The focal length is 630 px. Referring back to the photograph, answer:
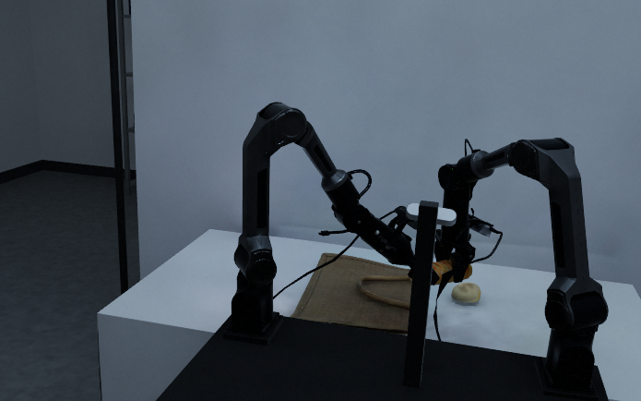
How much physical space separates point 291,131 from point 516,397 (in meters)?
0.61

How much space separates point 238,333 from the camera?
1232 mm

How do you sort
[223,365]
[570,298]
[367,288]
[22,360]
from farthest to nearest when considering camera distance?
[22,360]
[367,288]
[223,365]
[570,298]

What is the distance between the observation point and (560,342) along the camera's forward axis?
42.94 inches

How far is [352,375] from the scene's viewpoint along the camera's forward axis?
112.7cm

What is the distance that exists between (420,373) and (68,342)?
7.090 feet

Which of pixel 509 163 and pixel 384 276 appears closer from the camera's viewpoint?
pixel 509 163

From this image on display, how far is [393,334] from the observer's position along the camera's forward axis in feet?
4.19

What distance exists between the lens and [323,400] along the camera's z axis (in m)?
1.05

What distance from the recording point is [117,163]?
2227 mm

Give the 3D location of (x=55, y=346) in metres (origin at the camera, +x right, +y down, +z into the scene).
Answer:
(-1.154, 0.633, 2.760)

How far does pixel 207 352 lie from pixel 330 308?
1.368 ft

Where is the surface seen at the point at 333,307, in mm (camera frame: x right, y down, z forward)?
(31, 259, 1530)

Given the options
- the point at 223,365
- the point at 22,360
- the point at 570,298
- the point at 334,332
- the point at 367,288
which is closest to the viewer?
the point at 570,298

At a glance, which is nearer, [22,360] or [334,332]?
[334,332]

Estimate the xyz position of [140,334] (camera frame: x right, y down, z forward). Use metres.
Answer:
(-0.419, 0.313, 1.472)

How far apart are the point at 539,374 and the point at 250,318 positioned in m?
0.55

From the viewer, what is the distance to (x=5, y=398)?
2.38m

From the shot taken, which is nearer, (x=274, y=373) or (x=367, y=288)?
(x=274, y=373)

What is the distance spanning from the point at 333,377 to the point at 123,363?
0.63 m

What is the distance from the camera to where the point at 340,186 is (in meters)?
1.24

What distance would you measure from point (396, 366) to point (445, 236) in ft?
1.15

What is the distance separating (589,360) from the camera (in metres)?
1.07
